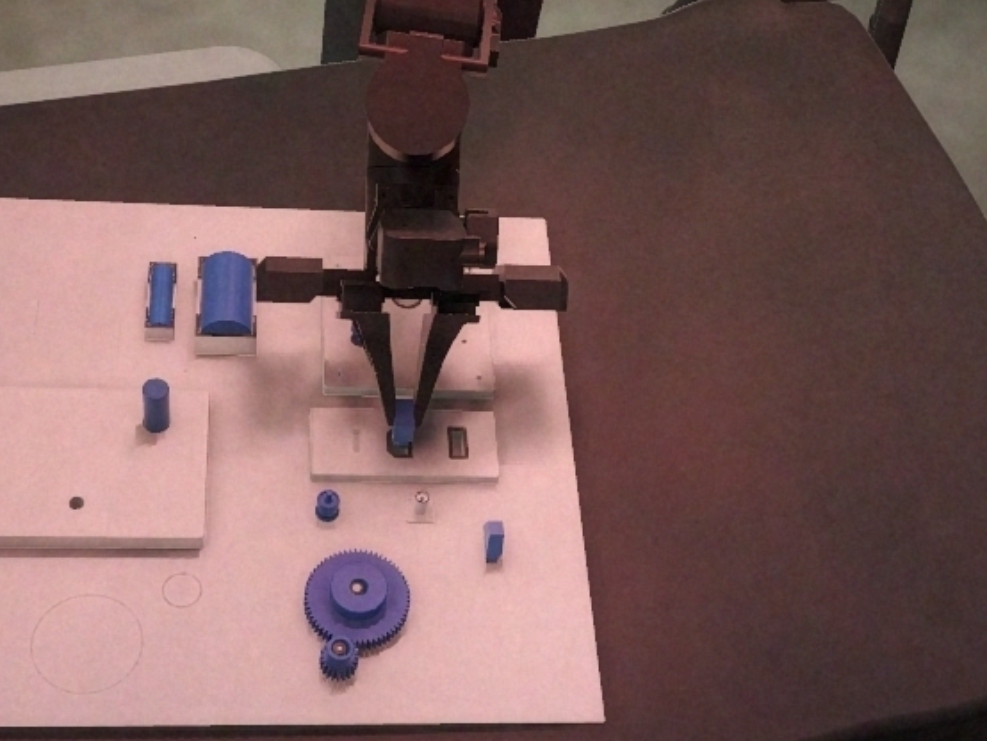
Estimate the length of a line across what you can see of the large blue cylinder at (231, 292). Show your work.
Physical size ≈ 3.3 cm
Opposite edges: (201, 291), (252, 293)
Size in the image = √((252 - 201)² + (293 - 291)²) = 51 px
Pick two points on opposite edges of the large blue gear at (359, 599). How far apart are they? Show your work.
Physical size ≈ 6.2 cm
Opposite edges: (306, 584), (407, 613)
Size in the image = √((407 - 306)² + (613 - 584)²) = 105 px
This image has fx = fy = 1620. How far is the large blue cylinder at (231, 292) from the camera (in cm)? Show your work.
Depth = focal length · physical size / size in the image = 1620 · 3.3 / 51 = 104.8 cm
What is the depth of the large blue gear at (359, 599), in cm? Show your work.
Depth = focal length · physical size / size in the image = 1620 · 6.2 / 105 = 95.7 cm
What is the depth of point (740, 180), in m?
1.211
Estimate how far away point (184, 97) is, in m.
1.188
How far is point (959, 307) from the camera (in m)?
1.165
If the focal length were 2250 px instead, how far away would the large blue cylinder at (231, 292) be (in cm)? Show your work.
Depth = focal length · physical size / size in the image = 2250 · 3.3 / 51 = 145.6 cm
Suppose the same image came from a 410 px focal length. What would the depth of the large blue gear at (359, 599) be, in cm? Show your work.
Depth = focal length · physical size / size in the image = 410 · 6.2 / 105 = 24.2 cm
